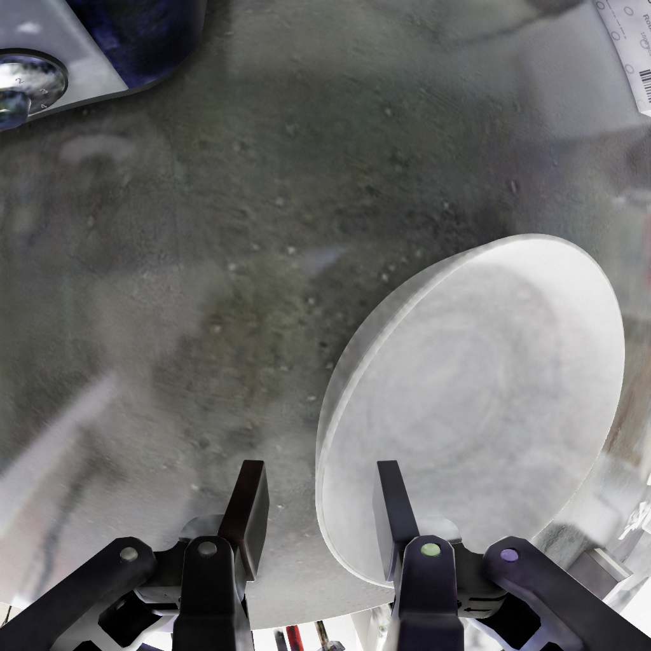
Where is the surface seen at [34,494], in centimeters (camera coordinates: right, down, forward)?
(-18.7, 10.8, 13.7)

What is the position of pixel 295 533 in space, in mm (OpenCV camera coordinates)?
(-19, 129, 180)

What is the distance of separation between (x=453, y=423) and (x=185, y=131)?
209mm

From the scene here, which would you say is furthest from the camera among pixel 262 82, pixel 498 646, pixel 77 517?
pixel 498 646

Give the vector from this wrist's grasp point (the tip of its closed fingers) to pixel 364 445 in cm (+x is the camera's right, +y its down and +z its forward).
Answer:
(2.2, 0.8, 5.8)

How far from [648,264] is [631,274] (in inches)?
1.76

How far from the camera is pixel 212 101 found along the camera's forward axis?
12.3 centimetres

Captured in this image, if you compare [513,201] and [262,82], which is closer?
[262,82]

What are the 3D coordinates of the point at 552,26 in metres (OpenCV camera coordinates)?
(0.185, -0.243, 0.147)

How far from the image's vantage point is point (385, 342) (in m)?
0.16

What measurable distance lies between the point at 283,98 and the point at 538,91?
175 mm

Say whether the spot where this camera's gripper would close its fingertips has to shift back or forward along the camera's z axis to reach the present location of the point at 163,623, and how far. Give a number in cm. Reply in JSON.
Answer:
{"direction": "back", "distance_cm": 5.4}

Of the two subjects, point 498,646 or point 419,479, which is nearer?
point 419,479

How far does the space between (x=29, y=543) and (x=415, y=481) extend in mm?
285

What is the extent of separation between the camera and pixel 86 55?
6.8cm

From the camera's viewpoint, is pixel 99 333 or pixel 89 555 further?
pixel 89 555

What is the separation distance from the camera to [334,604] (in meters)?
0.21

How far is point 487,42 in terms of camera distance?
0.466ft

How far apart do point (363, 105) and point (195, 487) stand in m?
0.22

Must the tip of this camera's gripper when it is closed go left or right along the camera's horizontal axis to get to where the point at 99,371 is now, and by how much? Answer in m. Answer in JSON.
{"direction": "left", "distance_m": 0.108}

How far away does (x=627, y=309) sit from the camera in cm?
21.7

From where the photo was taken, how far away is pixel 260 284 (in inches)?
5.75

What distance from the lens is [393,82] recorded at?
0.14 metres

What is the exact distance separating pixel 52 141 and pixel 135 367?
0.401 ft

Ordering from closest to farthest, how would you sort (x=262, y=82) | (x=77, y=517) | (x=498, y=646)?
(x=262, y=82) → (x=77, y=517) → (x=498, y=646)

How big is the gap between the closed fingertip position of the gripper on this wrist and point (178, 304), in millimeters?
96

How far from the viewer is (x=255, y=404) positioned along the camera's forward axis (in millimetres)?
157
